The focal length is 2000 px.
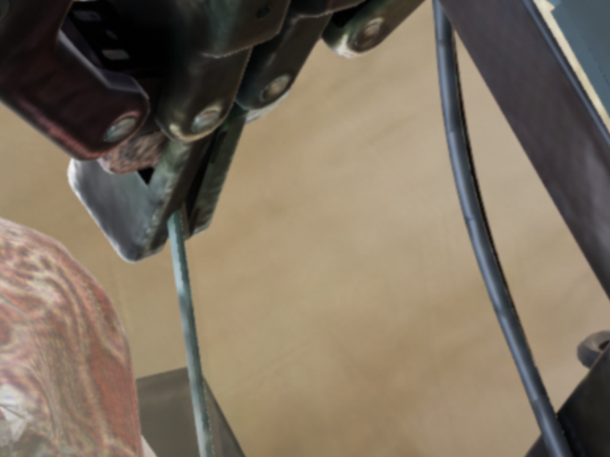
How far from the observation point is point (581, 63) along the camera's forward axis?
16.9cm

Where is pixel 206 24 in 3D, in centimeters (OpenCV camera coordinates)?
(-1.4, -2.9, 28.6)

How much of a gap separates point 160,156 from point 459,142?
0.420 meters

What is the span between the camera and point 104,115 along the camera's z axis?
0.289 metres

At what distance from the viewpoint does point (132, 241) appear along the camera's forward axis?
33.9cm

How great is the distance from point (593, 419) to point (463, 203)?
97 mm

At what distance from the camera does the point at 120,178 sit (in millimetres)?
336

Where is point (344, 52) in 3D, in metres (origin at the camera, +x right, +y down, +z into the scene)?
(0.006, -0.029, 0.324)

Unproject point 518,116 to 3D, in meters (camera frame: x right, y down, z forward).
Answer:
(0.072, -0.038, 0.674)

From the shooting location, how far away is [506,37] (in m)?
0.666

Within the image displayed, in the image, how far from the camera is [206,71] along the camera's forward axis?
297mm

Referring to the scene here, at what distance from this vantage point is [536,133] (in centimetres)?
66.5

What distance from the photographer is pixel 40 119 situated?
10.97 inches

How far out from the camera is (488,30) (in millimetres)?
677
